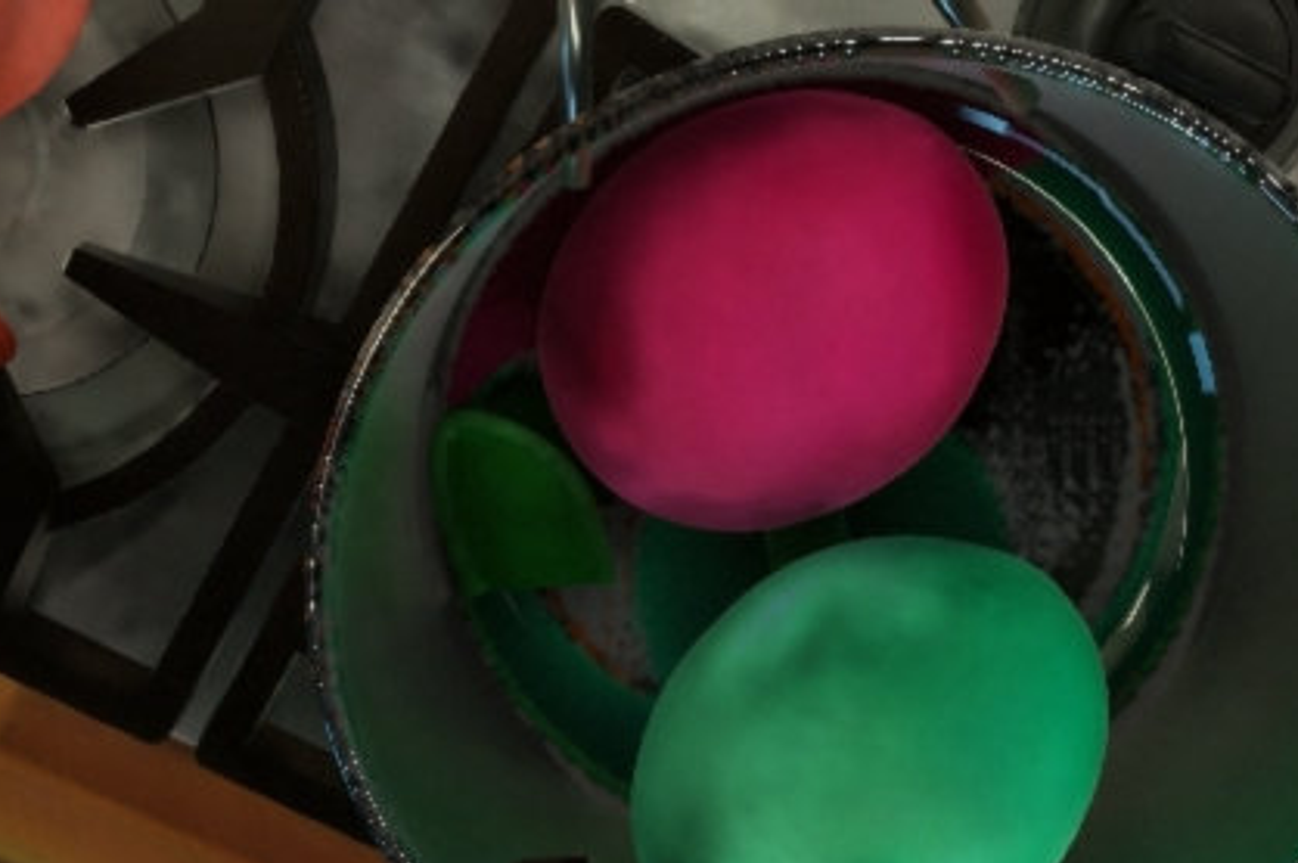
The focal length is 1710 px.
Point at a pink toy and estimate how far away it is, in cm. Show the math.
Position in the image: (777, 321)
Opposite edges: (667, 518), (877, 99)
Apparent size = √((877 − 667)² + (518 − 99)²) = 469 px
Real size ≈ 6.0 cm
Depth = focal length × real size / apparent size = 1710 × 6.0 / 469 = 21.9 cm
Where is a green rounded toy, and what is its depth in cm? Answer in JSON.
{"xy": [790, 830], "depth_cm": 20.0}
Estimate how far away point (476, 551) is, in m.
0.23
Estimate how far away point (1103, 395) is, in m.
0.25
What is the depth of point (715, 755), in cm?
20.4
